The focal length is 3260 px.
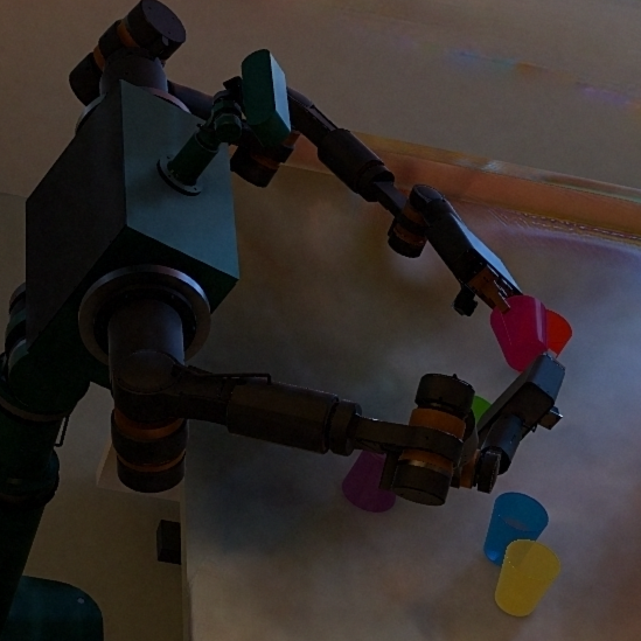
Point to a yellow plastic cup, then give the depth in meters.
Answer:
(522, 566), 4.505 meters

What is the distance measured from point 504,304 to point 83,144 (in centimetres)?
61.2

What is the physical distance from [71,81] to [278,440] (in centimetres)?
91.7

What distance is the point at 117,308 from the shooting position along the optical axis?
407.7 cm

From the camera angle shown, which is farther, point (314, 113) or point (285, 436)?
point (314, 113)

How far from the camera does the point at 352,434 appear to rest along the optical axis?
3.83 metres

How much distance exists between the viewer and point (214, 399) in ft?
12.67

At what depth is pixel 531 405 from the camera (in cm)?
421.9

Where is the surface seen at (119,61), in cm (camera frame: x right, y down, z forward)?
(-27.6, -35.6, 447.2)

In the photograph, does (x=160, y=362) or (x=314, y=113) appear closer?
(x=160, y=362)

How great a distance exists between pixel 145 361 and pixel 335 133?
0.93m

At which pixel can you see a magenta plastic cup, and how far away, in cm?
[521, 347], 438.8 cm

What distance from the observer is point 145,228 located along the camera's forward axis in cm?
407.8

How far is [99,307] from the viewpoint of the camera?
4078 millimetres

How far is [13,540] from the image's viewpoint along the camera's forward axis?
4.52m

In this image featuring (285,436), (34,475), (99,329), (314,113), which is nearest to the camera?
(285,436)

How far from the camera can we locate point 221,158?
4309 mm

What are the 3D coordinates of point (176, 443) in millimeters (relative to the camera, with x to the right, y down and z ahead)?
(-173, 147, 3927)

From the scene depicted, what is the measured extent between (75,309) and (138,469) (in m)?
0.29
